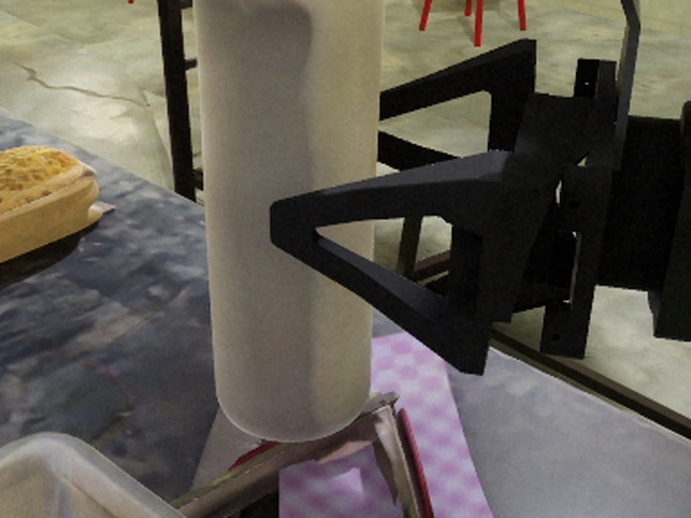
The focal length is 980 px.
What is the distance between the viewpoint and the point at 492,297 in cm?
28.3

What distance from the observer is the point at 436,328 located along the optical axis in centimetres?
29.9

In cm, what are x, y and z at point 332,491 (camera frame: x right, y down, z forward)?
(-0.7, 11.9, 50.1)

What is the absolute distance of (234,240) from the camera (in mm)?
340

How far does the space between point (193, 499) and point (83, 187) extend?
315 millimetres

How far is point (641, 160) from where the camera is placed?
0.303m

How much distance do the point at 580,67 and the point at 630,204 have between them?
2.97 inches

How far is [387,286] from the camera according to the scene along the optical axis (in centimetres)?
30.5

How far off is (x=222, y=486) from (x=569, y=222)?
10.50 inches

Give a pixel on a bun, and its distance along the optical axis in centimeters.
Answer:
[2,209], 67.0 centimeters

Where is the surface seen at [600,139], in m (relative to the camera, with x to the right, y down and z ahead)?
(0.075, -0.035, 0.293)

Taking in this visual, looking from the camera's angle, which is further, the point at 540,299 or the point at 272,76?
the point at 540,299

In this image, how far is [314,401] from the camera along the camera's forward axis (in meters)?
0.370

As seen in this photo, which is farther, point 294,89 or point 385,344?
point 385,344

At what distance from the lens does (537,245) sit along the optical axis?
0.336 m

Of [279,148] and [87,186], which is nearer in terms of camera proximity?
[279,148]

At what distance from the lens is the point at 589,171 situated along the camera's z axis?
27.5cm

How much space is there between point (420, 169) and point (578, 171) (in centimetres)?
4.5
